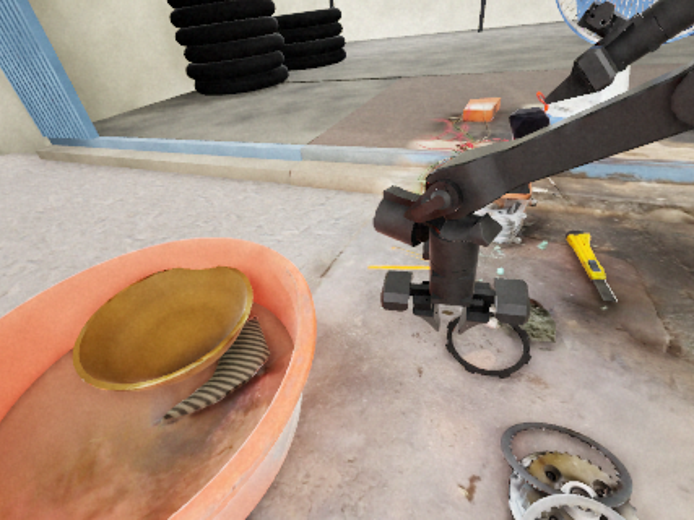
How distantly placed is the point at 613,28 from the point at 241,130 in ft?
3.90

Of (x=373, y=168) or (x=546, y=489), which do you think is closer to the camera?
(x=546, y=489)

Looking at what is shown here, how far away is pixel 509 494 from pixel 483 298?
0.22 m

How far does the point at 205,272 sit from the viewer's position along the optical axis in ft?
1.93

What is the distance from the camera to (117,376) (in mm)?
451

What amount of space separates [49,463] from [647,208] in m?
1.10

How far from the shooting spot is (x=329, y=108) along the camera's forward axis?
151.2 cm

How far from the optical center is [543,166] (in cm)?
28.1

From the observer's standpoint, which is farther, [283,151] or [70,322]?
[283,151]

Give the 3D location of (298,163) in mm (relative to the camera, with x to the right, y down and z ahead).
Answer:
(-162, -320, 1111)

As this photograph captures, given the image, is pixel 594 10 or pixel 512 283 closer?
pixel 512 283

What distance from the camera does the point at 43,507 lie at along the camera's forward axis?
0.35m

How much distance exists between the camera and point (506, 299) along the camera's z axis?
42.9 centimetres

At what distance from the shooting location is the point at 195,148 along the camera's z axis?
128.9 cm

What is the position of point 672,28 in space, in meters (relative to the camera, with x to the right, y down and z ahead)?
(0.458, -0.327, 0.489)

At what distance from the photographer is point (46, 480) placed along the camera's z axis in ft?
1.23

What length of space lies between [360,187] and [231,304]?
57.0 cm
